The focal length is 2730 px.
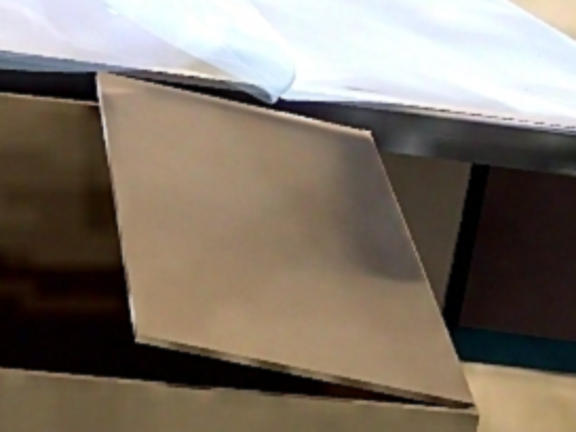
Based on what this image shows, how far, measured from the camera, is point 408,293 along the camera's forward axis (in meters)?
1.669

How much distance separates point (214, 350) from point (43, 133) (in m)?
0.425

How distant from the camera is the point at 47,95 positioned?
1911 millimetres

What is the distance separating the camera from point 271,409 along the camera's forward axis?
5.003ft

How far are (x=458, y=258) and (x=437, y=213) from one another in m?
0.257

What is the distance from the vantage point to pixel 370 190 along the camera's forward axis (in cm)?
181.5

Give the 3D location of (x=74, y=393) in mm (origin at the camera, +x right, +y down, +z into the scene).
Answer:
(-117, 98, 1506)

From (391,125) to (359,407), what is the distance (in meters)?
0.436

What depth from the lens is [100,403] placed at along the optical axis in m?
1.511

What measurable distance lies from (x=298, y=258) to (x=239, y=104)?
252 millimetres

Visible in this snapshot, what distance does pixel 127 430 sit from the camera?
1520 millimetres

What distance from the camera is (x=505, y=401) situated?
1911 millimetres

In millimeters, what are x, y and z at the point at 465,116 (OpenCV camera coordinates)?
(125, -70, 1938)

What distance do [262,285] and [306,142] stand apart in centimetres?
26.7

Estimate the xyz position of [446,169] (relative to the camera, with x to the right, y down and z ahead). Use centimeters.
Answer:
(18.7, -5.5, 324.0)

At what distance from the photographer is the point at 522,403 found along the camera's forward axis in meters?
1.912

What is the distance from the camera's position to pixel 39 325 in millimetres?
1956
